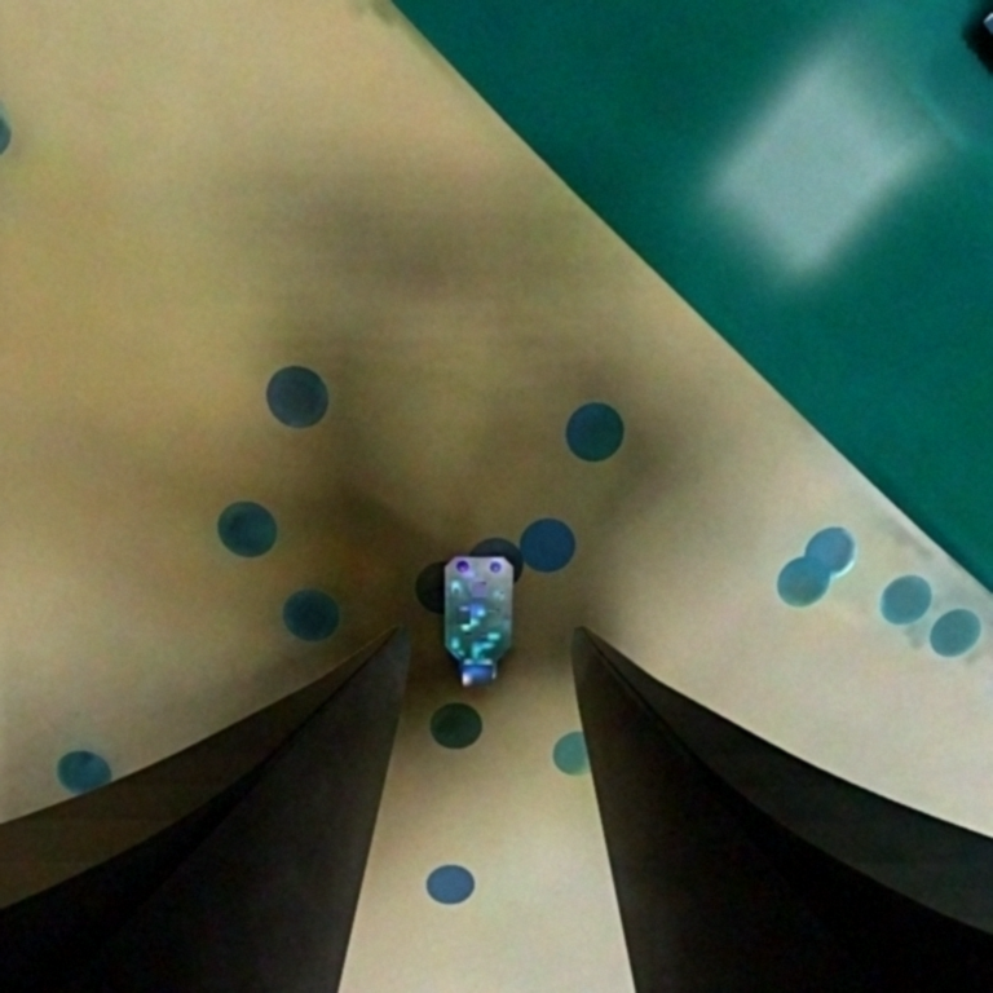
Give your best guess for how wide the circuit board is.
around 21 millimetres
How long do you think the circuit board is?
around 41 millimetres
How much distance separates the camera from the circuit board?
around 137 millimetres
